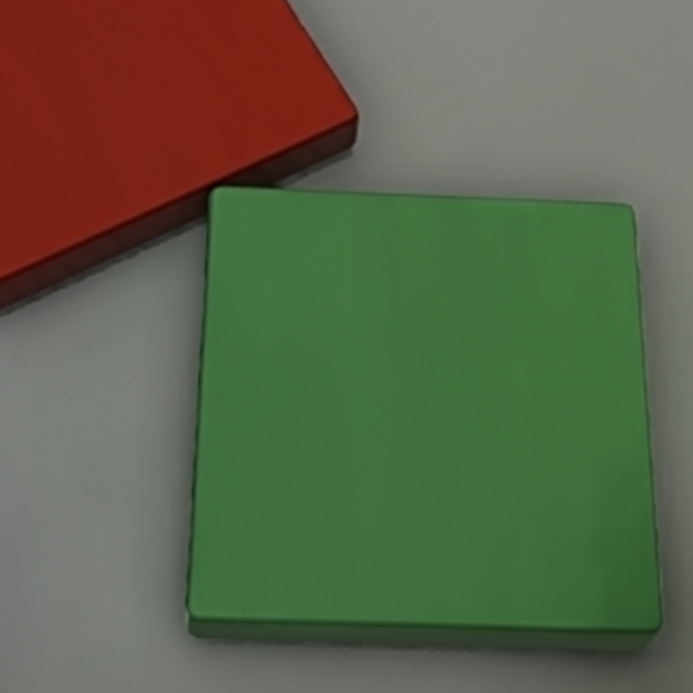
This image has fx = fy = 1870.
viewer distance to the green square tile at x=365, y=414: 102 mm
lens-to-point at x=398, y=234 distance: 107 mm
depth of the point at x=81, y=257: 107 mm
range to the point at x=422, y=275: 106 mm
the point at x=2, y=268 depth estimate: 104 mm
